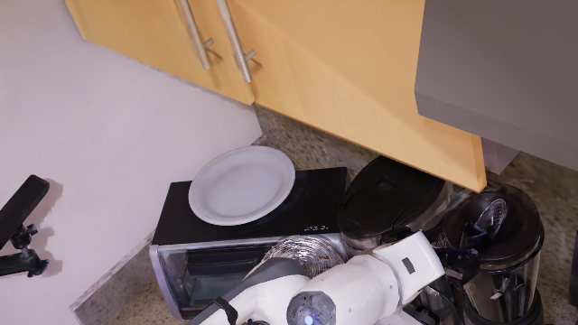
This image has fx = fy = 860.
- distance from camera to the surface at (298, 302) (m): 1.02
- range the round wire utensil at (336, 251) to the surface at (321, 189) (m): 0.25
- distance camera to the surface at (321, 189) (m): 1.68
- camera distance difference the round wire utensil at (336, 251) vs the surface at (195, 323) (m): 0.44
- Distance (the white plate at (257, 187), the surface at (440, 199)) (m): 0.42
